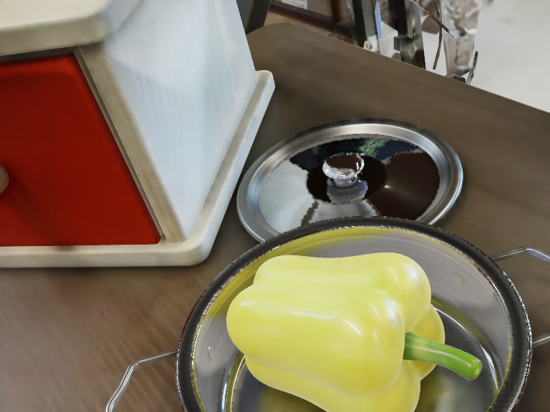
<question>depth from camera for the yellow bell pepper @ [353, 307]
I need it in mm. Tell me briefly.</question>
<answer>The yellow bell pepper @ [353, 307] sits 170 millimeters from the camera.</answer>
<question>Depth estimate for the surface at [119, 337], please. I need it in mm. Use a full sentence.</question>
<answer>The photo places the surface at [119, 337] at a depth of 246 millimeters.</answer>
<question>which one is more distant the surface at [223, 240] or the surface at [483, 41]
Use a full sentence.</question>
<answer>In this photo, of the surface at [223, 240] and the surface at [483, 41], the more distant one is the surface at [483, 41].</answer>
<question>Please give distance of the yellow bell pepper @ [353, 307] from the surface at [527, 280]. I need it in mm. Use a full sentence.</question>
<answer>The actual distance between the yellow bell pepper @ [353, 307] and the surface at [527, 280] is close to 88 millimeters.</answer>
<question>So how far away from us is the surface at [130, 401] in this picture? I need it in mm. Use a full sentence.</question>
<answer>The surface at [130, 401] has a depth from the camera of 222 millimeters.</answer>
<question>Need depth of the surface at [527, 280] from the camera. I need it in mm. Tell me briefly.</question>
<answer>The surface at [527, 280] is at a depth of 226 millimeters.</answer>
<question>Guess how far the surface at [135, 310] is from the lens. I need it in mm. Use a full sentence.</question>
<answer>From the lens, the surface at [135, 310] is about 256 millimeters away.</answer>
